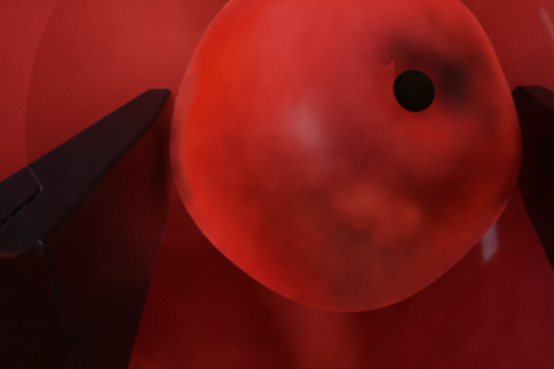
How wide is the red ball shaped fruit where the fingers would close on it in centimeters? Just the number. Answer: 5.2
